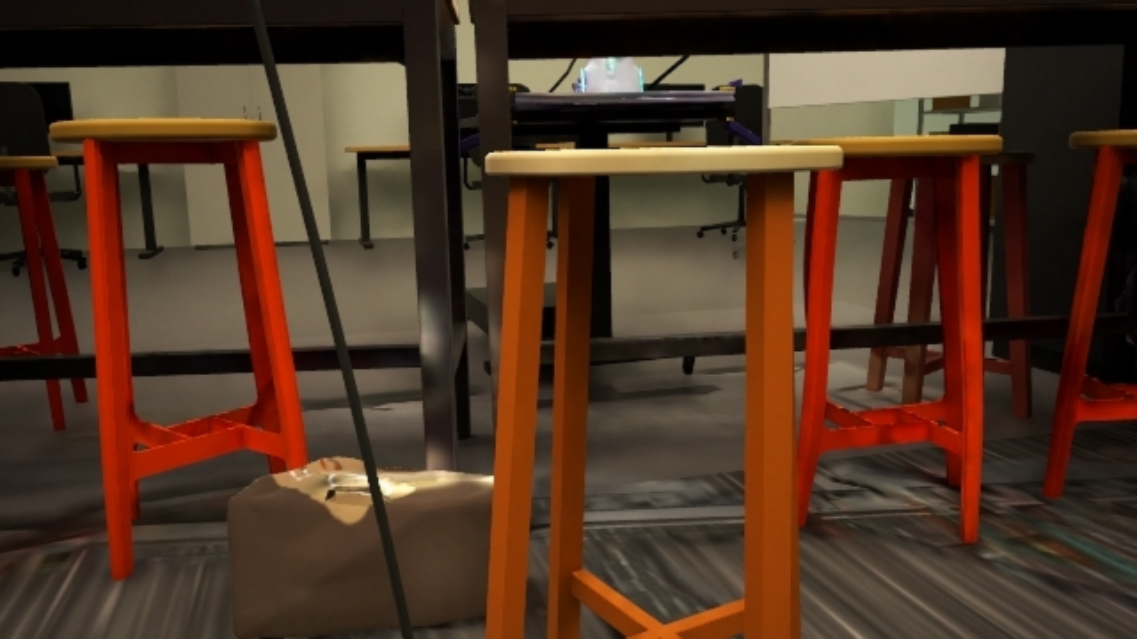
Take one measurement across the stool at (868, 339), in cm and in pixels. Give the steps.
Actual size ≈ 26.7 cm
Endpoints: (806, 339), (982, 339)
Size in pixels = 982 - 806 = 176 px
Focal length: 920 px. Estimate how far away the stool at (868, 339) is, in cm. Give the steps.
Distance from the camera = focal length · actual size / size in pixels = 920 · 26.7 / 176 = 139.6 cm
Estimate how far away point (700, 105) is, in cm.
222.8
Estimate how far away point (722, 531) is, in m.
1.536
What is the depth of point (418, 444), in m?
2.039
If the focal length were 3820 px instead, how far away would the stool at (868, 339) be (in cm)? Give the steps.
Distance from the camera = focal length · actual size / size in pixels = 3820 · 26.7 / 176 = 579.5 cm
